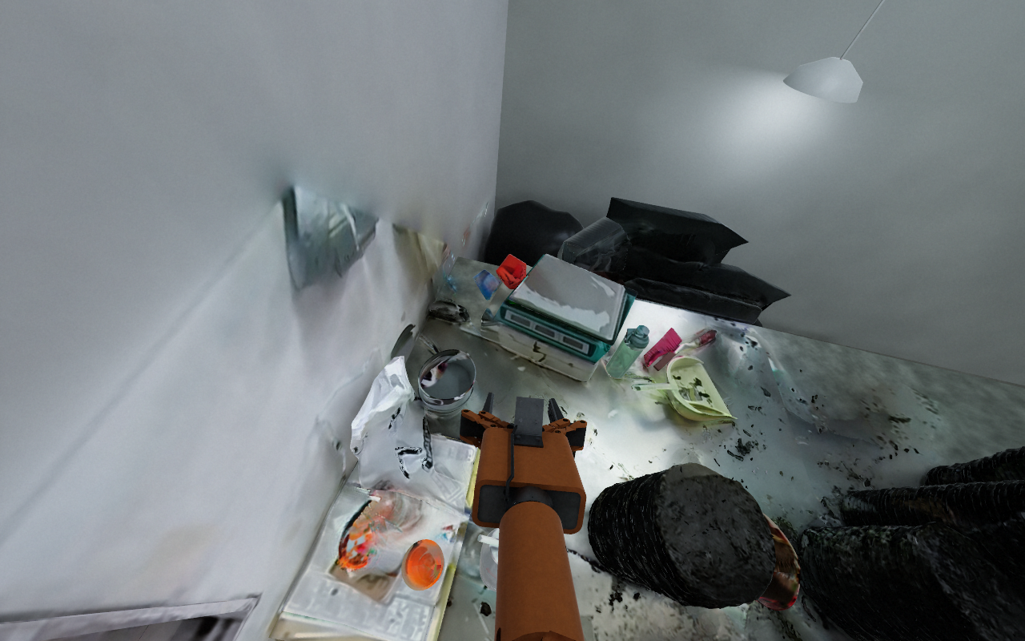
What's the actual width across the weighing scale tray at pixel (x=548, y=292)?
about 32.8 cm
How far away from the viewer does the white plastic bag at pixel (x=399, y=451) sit?
about 83.8 cm
Hey, how wide's the grey metal cylinder?
about 15.4 cm
The weighing scale tray at pixel (x=548, y=292) — depth?
about 100.3 cm
Depth estimate for the green dustpan, please.
about 109.7 cm
